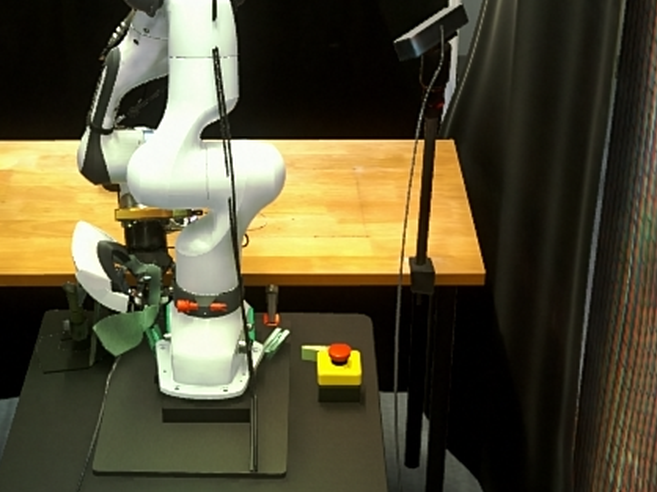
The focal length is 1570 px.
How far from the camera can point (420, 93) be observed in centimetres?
376.5

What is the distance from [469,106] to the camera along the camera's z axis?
3.520 metres

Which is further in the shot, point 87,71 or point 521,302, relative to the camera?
point 87,71

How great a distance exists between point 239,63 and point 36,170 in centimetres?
61.6

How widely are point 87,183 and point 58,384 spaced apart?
2.410 ft

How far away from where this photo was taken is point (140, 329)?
2.777m

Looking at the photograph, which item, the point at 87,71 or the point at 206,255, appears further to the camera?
the point at 87,71

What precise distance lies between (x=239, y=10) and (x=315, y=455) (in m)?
1.456

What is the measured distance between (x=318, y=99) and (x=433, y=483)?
99.2 cm

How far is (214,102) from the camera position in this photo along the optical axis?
2.482 m

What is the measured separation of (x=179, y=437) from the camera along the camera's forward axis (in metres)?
2.550

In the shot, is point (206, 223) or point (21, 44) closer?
point (206, 223)

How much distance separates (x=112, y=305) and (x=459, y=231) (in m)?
0.814

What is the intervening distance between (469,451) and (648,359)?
3.275 feet

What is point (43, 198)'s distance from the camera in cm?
326.6

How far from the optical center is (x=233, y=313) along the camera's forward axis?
8.595 ft

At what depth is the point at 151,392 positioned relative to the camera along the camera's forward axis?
2.662 m

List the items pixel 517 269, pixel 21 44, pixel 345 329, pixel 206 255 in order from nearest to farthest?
pixel 206 255
pixel 345 329
pixel 517 269
pixel 21 44

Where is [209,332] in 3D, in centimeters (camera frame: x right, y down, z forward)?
(-19.6, 14.3, 258.9)

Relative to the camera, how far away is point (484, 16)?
11.493ft

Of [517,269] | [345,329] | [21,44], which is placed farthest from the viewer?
[21,44]

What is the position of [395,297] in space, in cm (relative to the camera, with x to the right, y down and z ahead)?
(17.1, 13.3, 403.4)

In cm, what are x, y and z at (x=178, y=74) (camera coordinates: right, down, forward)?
(-23.7, -27.1, 248.3)
